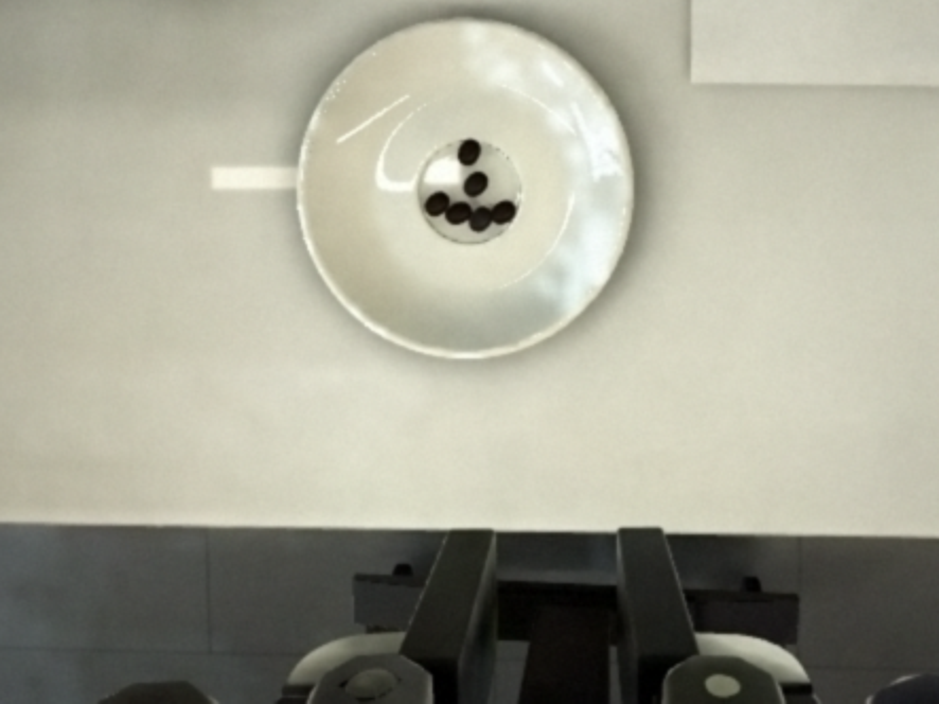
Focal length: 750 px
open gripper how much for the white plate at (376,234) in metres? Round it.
About 0.12 m.

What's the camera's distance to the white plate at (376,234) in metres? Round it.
About 0.28 m.

